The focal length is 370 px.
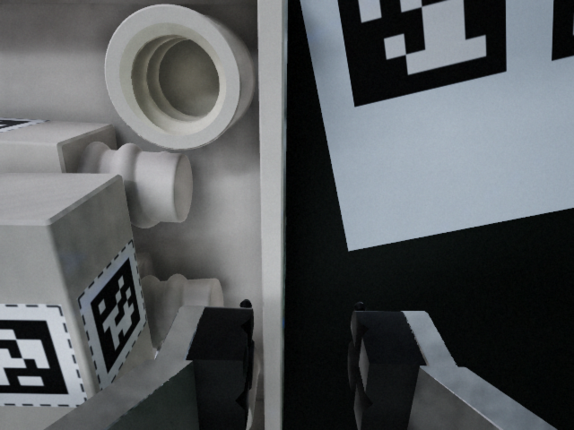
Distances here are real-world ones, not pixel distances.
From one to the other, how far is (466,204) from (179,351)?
110 millimetres

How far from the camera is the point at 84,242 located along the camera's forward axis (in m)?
0.075

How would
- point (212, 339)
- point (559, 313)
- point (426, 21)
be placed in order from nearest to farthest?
point (212, 339)
point (426, 21)
point (559, 313)

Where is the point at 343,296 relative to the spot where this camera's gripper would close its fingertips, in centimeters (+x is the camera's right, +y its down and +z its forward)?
(1.9, 0.7, 6.7)

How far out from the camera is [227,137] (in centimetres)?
11.8

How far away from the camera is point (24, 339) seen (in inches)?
2.91

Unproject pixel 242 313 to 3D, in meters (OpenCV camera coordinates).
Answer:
(-0.009, 0.019, 0.073)

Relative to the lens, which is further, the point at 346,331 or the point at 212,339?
the point at 346,331

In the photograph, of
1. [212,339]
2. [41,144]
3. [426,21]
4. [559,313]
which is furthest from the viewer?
[559,313]

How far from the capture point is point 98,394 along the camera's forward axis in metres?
0.053

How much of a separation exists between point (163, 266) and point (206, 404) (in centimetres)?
8.0

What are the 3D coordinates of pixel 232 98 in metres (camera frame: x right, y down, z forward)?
(-0.013, -0.028, 0.089)

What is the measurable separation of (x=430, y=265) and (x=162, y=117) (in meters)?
0.107

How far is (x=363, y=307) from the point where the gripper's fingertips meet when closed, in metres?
0.015

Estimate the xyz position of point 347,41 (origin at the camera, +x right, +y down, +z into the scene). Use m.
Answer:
(0.018, -0.052, 0.112)

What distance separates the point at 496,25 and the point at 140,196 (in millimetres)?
113

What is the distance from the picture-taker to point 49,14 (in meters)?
0.106

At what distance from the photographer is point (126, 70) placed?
0.088 metres

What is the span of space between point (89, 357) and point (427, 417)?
6.6 cm

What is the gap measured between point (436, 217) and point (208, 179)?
0.265 feet

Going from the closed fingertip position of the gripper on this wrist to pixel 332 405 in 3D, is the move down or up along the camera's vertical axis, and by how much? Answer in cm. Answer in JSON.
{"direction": "down", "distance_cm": 6.1}

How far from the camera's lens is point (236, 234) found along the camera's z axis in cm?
13.1

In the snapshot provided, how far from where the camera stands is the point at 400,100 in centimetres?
11.9

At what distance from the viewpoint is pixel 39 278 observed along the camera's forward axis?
0.069 meters

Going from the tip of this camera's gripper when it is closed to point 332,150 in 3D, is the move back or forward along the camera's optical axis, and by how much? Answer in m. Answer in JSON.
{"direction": "forward", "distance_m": 0.044}

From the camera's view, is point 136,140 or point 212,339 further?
point 136,140
